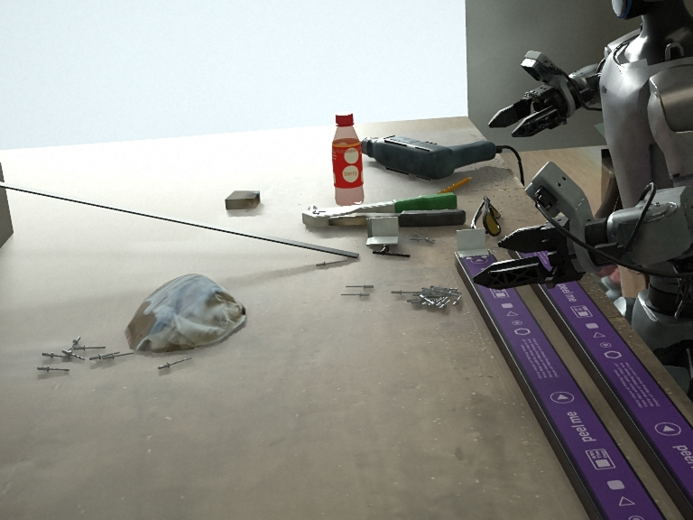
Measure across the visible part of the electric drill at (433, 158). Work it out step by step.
Physical span ≈ 24.1 cm
Opposite edges: (368, 155), (484, 161)
Span in the image = √((484 - 368)² + (161 - 155)²) = 116 px
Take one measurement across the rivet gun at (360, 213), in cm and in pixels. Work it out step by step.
Physical span ≈ 24.6 cm
Opposite edges: (302, 217), (448, 209)
Span in the image = √((448 - 302)² + (217 - 209)²) = 146 px
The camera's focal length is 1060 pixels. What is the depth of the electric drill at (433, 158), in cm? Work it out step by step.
Depth = focal length · physical span / span in the image = 1060 · 24.1 / 116 = 220.2 cm
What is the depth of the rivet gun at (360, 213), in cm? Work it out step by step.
Depth = focal length · physical span / span in the image = 1060 · 24.6 / 146 = 178.6 cm
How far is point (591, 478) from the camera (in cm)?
97.2
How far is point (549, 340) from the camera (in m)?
1.26
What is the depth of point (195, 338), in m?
1.36
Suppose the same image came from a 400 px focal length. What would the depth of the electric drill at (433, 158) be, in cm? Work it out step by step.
Depth = focal length · physical span / span in the image = 400 · 24.1 / 116 = 83.1 cm
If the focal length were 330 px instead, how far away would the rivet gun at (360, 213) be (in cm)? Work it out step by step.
Depth = focal length · physical span / span in the image = 330 · 24.6 / 146 = 55.6 cm
